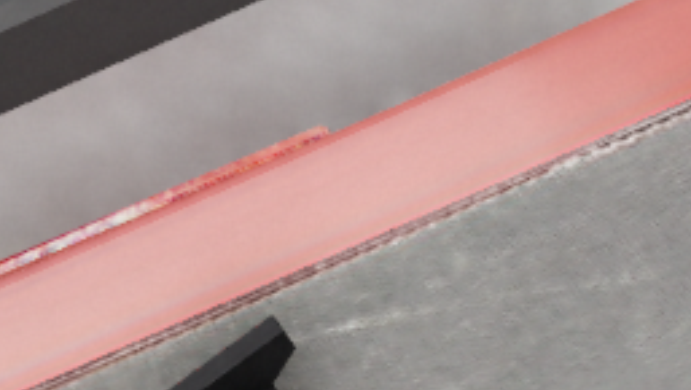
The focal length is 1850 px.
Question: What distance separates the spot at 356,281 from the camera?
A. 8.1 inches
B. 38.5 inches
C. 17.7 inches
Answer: C. 17.7 inches

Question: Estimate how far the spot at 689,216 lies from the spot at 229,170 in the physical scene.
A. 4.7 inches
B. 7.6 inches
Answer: A. 4.7 inches

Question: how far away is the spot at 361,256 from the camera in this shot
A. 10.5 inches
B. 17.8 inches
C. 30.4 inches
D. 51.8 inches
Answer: B. 17.8 inches

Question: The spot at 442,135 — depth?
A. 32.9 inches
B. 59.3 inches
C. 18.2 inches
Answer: C. 18.2 inches

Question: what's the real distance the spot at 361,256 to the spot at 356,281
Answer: 0.3 inches

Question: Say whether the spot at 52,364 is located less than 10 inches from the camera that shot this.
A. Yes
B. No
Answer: B. No

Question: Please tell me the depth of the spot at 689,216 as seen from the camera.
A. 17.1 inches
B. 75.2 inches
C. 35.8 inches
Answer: A. 17.1 inches

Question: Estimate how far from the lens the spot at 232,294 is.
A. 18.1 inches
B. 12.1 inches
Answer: A. 18.1 inches

